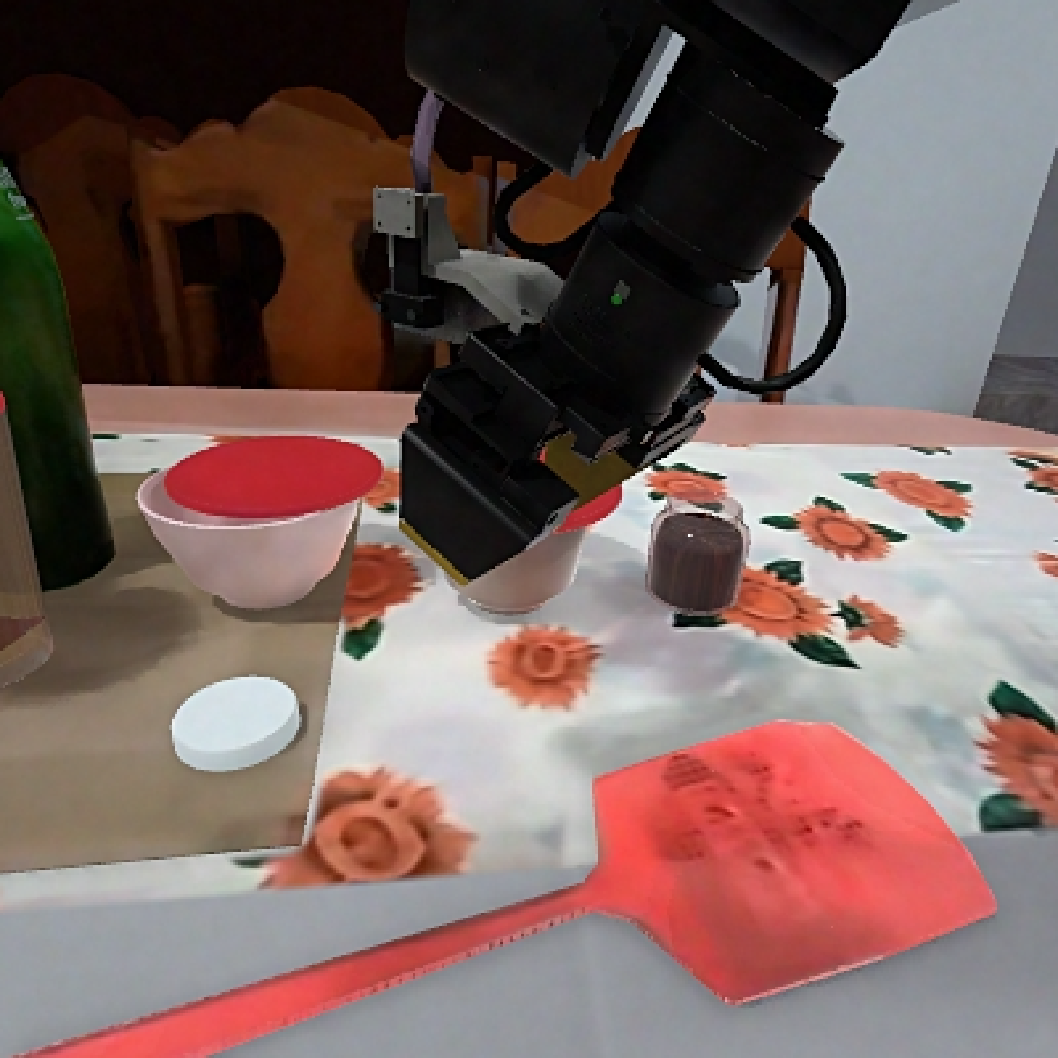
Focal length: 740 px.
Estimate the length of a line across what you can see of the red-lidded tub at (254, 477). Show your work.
True size ≈ 12.5 cm
Edge pixels: (164, 477), (382, 477)
Apparent size = 382 − 164 = 218 px
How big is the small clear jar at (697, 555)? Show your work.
True size ≈ 8.9 cm
Edge pixels: (690, 615), (706, 489)
Apparent size = √((706 − 690)² + (615 − 489)²) = 127 px
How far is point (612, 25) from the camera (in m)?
0.20
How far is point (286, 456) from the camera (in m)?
0.48
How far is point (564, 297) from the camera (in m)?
0.26
